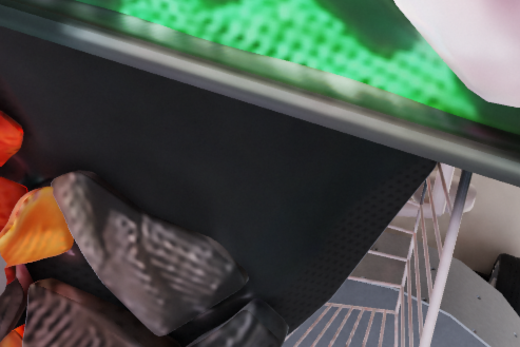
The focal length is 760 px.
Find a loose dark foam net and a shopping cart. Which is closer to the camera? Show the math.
Loose dark foam net: at (194, 278), depth ≈ 49.9 cm
Shopping cart: at (442, 197), depth ≈ 105.5 cm
Comparison: 49.9 < 105.5
Closer: loose dark foam net
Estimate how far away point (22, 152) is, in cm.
53.8
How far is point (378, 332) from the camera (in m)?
0.918
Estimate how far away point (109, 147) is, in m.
0.512
